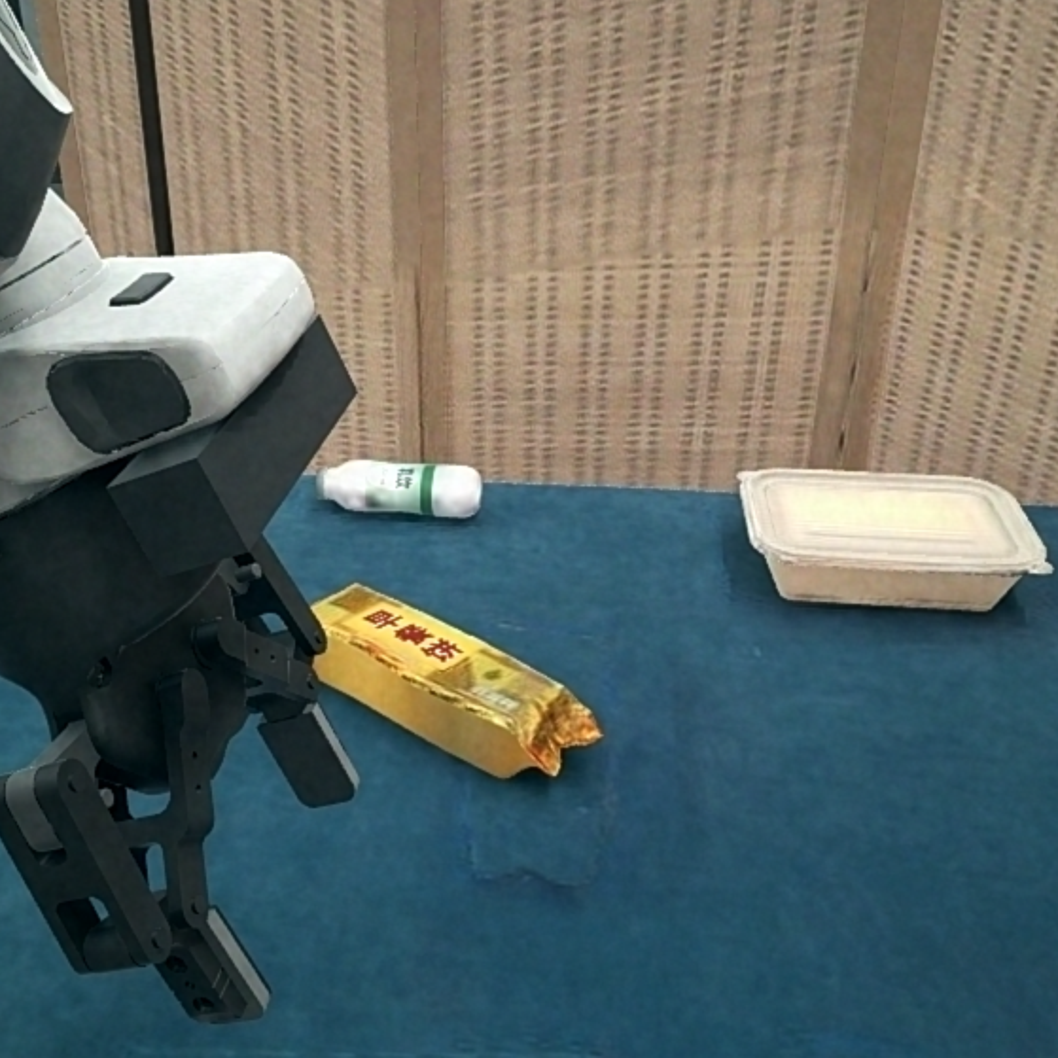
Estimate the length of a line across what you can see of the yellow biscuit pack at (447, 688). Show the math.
True size ≈ 6.7 cm
Opposite edges: (422, 736), (474, 637)
Apparent size = sqrt((474 - 422)^2 + (736 - 637)^2) = 112 px
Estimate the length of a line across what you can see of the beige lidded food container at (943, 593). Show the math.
True size ≈ 14.7 cm
Opposite edges: (774, 578), (1002, 595)
Apparent size = sqrt((1002 - 774)^2 + (595 - 578)^2) = 229 px
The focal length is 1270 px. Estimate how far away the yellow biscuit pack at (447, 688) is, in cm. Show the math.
Depth = focal length * true size / apparent size = 1270 * 6.7 / 112 = 76.0 cm
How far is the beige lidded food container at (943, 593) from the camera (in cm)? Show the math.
Depth = focal length * true size / apparent size = 1270 * 14.7 / 229 = 81.5 cm
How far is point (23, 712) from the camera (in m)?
0.766
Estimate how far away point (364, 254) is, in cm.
154.4
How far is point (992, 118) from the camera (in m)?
1.192
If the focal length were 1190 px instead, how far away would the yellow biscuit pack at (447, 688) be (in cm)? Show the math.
Depth = focal length * true size / apparent size = 1190 * 6.7 / 112 = 71.2 cm
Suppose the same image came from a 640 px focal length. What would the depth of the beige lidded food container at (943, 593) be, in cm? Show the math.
Depth = focal length * true size / apparent size = 640 * 14.7 / 229 = 41.1 cm
